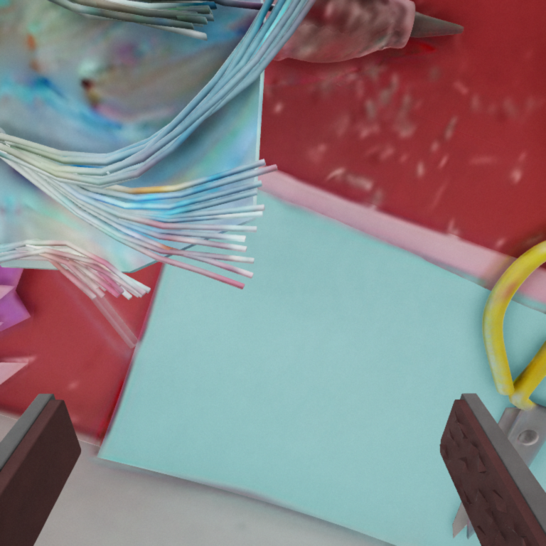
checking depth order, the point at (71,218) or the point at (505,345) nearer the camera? point at (71,218)
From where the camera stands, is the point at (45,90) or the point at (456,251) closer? point at (45,90)
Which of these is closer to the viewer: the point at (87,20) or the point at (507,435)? point at (87,20)
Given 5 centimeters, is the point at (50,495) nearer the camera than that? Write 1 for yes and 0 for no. 0
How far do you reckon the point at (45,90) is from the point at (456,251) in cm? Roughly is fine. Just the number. 21
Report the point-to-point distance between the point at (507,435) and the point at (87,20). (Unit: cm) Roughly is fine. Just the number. 30
